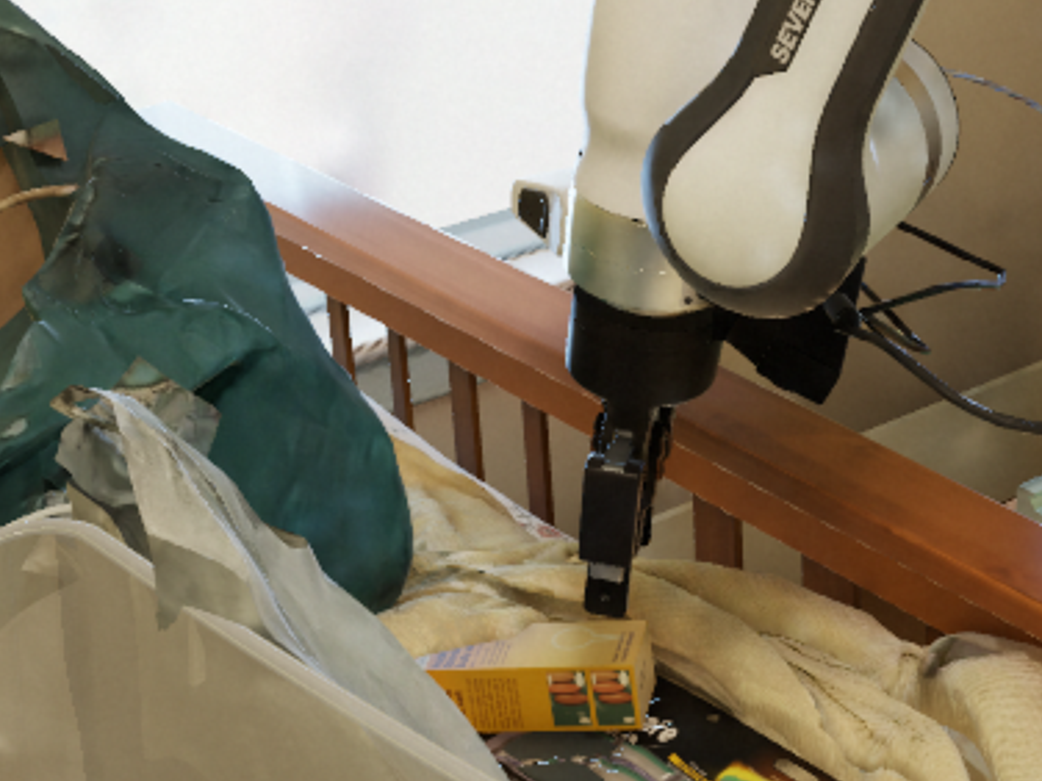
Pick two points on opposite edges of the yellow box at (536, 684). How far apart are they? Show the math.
True span ≈ 6.0 cm
Edge pixels: (535, 623), (537, 730)
Span in pixels = sqrt((537 - 535)^2 + (730 - 623)^2) = 107 px
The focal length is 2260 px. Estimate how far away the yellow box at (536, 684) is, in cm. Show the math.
Depth = focal length * true span / span in pixels = 2260 * 6.0 / 107 = 126.7 cm
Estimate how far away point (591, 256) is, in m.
1.073
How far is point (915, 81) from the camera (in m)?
1.013
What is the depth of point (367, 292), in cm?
161.2
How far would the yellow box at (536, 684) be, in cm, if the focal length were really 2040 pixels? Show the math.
Depth = focal length * true span / span in pixels = 2040 * 6.0 / 107 = 114.4 cm
